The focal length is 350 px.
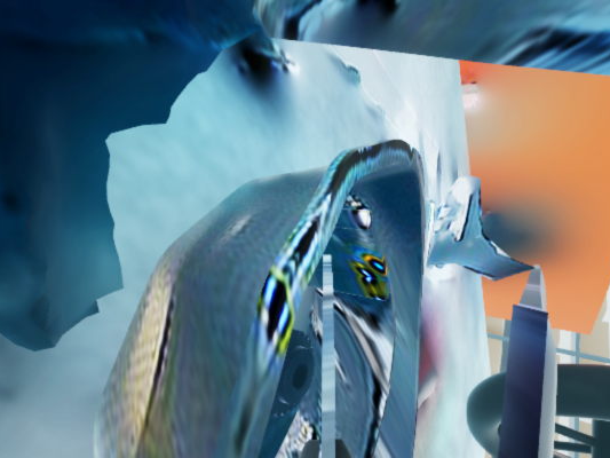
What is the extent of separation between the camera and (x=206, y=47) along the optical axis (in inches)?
4.91

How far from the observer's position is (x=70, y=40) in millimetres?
87

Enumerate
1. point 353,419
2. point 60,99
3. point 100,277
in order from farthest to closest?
point 353,419
point 100,277
point 60,99

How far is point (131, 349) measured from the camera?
0.104m

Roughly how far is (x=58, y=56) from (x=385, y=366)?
0.567 feet

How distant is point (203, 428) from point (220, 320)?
0.024 metres

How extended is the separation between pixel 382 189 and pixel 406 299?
0.065 metres

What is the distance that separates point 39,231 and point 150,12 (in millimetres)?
67

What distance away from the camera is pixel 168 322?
0.321 ft

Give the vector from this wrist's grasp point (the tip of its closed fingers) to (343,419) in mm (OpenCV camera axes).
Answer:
(15, 35, 82)

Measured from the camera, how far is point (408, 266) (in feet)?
0.653

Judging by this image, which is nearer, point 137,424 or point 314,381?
point 137,424

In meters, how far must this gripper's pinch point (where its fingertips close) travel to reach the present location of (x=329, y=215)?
0.065

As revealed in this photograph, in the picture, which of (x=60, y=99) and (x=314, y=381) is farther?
(x=314, y=381)

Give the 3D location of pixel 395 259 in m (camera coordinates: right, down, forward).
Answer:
(0.054, 0.018, 0.203)

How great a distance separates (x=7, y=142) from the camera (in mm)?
80

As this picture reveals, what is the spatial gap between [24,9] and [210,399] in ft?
0.304

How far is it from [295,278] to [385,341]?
11.5 cm

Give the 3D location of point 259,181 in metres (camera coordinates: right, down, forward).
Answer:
(-0.018, -0.019, 0.141)

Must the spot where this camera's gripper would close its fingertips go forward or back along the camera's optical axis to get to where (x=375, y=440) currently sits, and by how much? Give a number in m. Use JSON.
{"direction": "forward", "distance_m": 0.070}

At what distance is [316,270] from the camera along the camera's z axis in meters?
0.181

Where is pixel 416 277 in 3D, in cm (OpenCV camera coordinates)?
(6.4, 2.8, 19.6)

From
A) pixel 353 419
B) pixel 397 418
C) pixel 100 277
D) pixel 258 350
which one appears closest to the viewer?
pixel 258 350

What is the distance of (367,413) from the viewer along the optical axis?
17.2 centimetres

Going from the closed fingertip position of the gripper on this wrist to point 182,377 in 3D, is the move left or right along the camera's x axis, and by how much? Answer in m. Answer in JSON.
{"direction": "left", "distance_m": 0.035}

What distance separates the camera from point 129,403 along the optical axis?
0.312 feet

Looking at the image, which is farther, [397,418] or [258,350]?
[397,418]
